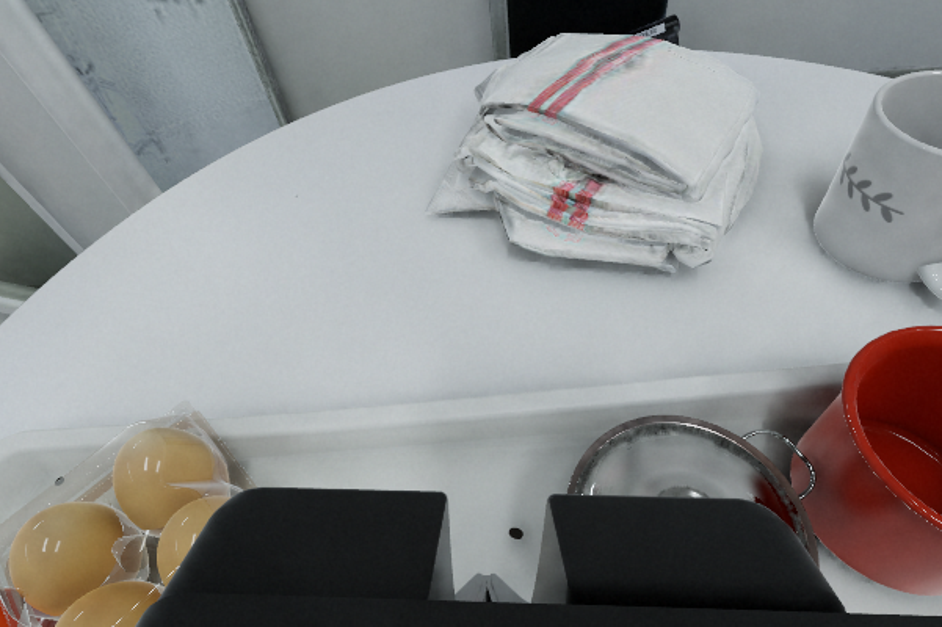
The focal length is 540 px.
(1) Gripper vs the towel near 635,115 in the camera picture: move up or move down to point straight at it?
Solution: up
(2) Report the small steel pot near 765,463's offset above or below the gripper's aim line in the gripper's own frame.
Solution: down 0.030 m
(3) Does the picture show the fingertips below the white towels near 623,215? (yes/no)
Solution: yes
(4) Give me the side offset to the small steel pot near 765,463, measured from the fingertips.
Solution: right 0.122 m
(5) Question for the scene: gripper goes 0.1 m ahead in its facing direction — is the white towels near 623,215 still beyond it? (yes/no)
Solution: yes
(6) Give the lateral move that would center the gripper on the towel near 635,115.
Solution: right 0.091 m
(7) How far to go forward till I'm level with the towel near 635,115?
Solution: about 0.251 m
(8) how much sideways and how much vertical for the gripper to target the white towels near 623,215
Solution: right 0.084 m; up 0.047 m
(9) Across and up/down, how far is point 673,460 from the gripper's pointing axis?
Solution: right 0.082 m; down 0.029 m
